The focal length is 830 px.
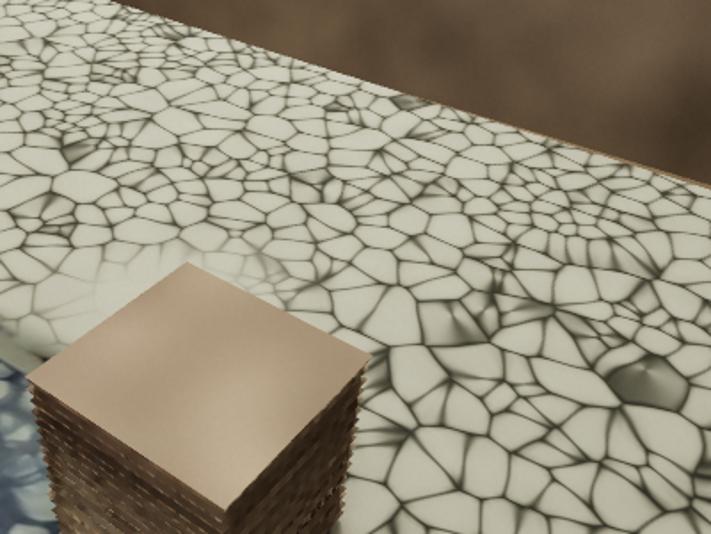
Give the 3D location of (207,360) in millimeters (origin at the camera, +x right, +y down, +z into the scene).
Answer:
(-63, 38, 333)

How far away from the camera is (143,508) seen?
1.034ft

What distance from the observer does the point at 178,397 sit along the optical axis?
31.5 cm

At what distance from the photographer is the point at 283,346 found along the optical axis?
0.35 metres

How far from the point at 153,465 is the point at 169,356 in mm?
54

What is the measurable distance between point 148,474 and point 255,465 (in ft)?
0.14

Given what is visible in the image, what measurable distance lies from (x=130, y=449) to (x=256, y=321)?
0.281ft

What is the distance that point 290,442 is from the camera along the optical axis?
12.15 inches

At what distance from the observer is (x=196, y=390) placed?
1.047 feet

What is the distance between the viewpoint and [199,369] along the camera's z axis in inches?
12.94

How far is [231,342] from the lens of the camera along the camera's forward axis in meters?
0.34

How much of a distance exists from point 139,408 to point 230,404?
35 millimetres

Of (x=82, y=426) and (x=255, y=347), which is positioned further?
(x=255, y=347)

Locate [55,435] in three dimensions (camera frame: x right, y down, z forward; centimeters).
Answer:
(-12.5, 6.9, 32.3)

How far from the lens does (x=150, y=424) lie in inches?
11.88

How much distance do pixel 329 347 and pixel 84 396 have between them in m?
0.10

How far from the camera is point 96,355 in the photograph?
12.88 inches

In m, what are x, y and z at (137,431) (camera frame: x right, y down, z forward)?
(-0.083, 0.061, 0.298)

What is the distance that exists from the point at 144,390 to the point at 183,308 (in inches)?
2.06
